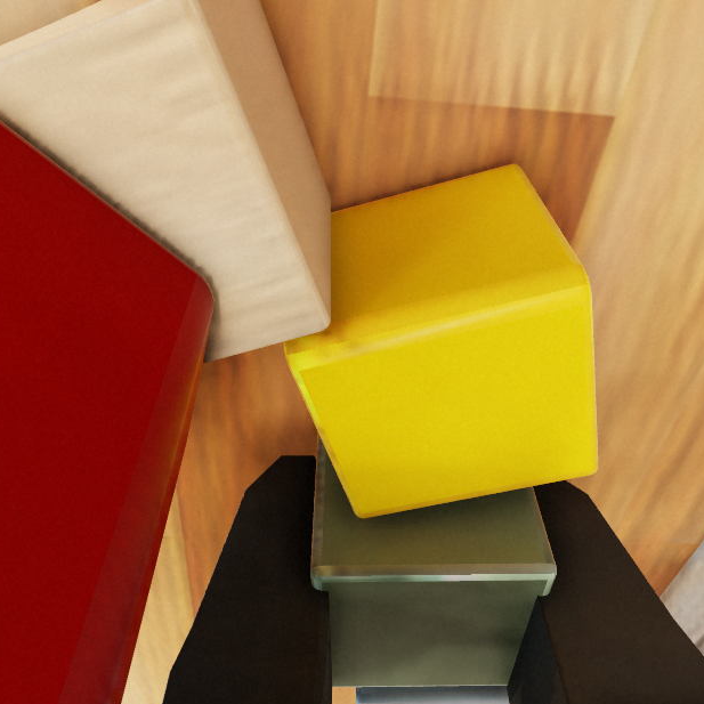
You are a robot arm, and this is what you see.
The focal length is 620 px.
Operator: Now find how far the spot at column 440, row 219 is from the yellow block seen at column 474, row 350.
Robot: 18 mm
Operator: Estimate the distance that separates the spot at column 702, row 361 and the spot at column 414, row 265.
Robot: 62 mm
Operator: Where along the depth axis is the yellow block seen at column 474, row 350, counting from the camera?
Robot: 60 mm
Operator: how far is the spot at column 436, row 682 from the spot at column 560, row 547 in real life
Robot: 28 mm
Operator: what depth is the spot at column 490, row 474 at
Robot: 71 mm
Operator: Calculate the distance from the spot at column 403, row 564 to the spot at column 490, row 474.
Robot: 15 mm
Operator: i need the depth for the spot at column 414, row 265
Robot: 65 mm
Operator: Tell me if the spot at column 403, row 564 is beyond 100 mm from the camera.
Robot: nope
